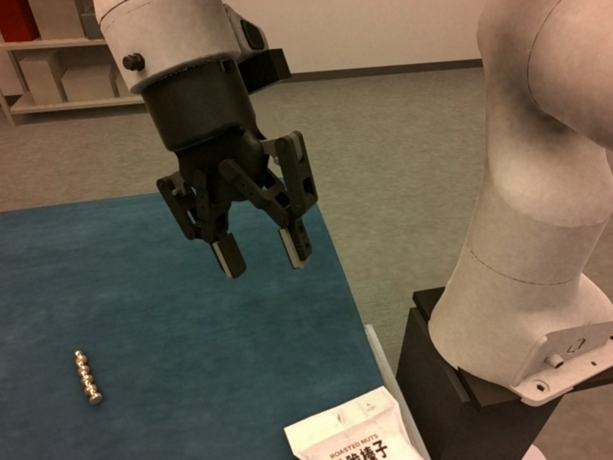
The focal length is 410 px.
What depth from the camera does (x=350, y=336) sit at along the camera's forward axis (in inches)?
20.30

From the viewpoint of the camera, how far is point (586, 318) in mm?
425

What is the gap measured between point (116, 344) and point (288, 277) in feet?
0.785

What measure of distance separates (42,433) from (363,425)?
12.82 inches

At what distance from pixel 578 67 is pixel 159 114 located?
0.279 meters

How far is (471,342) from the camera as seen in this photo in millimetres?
448

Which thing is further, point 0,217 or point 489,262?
point 0,217

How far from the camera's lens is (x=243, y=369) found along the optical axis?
1.572ft

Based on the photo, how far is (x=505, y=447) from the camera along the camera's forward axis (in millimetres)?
548

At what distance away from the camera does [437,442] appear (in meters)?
0.527

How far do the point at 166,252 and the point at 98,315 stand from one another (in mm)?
141

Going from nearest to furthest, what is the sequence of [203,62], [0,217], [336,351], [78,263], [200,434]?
[203,62]
[200,434]
[336,351]
[78,263]
[0,217]

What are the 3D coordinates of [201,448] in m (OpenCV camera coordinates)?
(-0.104, 0.216, 0.407)

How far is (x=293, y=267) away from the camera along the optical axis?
1.091ft

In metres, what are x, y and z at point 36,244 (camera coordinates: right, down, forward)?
(-0.440, 0.024, 0.668)

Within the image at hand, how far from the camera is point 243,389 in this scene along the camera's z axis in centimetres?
45.9

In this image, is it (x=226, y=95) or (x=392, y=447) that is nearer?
(x=226, y=95)

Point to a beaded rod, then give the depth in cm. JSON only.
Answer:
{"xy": [83, 370], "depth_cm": 46.8}
